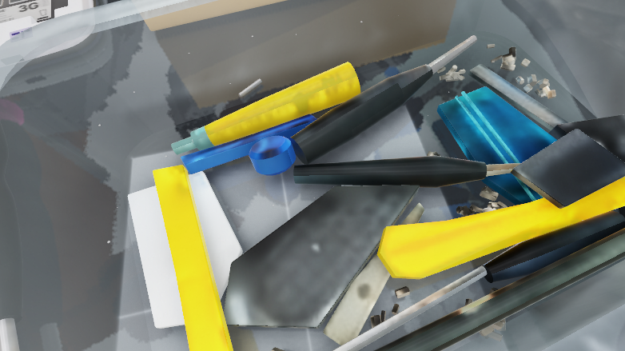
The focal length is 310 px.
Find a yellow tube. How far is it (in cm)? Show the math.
Pixel: (279, 110)
Edges: (210, 140), (357, 77)
Size in the image = sqrt((357 - 210)^2 + (140 - 77)^2) = 160 px
Physical size: about 5.3 cm
Depth = focal length * physical size / size in the image = 310 * 5.3 / 160 = 10.3 cm
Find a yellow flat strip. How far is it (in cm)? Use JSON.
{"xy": [188, 251], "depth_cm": 8.3}
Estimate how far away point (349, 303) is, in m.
0.082
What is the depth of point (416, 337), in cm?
7.3
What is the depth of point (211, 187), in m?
0.099
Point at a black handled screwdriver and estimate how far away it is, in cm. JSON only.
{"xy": [384, 172], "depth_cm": 9.3}
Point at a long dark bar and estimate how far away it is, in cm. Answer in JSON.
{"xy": [622, 245], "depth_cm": 7.8}
